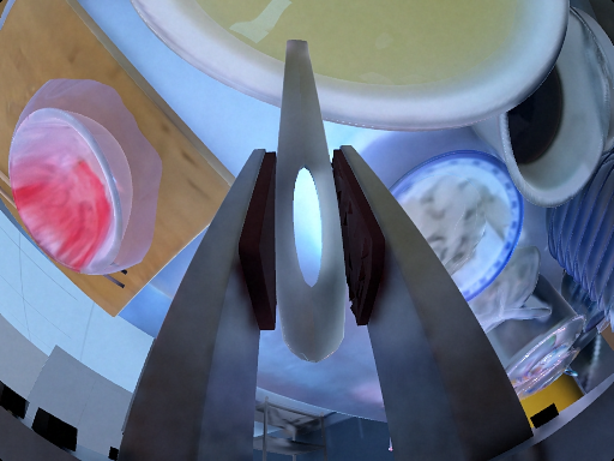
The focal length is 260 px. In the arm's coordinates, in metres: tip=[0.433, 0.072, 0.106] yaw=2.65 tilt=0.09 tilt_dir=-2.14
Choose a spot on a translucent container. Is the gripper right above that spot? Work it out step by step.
Translucent container: pixel (86, 180)
Where the gripper would land: (297, 123)
Gap right in the picture ≈ -0.195 m
Gap up in the picture ≈ -0.017 m
Picture right, in the arm's axes = (cos(yaw), sin(yaw)) = (cos(2.65), sin(2.65)) = (-0.882, 0.472)
Picture up, in the arm's axes = (-sin(yaw), cos(yaw)) = (-0.472, -0.882)
Move = gap right × picture right + gap up × picture up = -0.195 × (-0.882, 0.472) + (-0.017) × (-0.472, -0.882) = (0.180, -0.077) m
Target = tip + move = (0.433, 0.072) + (0.180, -0.077) = (0.613, -0.005) m
Length of the move = √(0.180² + (-0.077)²) = 0.196 m
Lined up (within 0.02 m)? 0.196 ≥ 0.02, so no
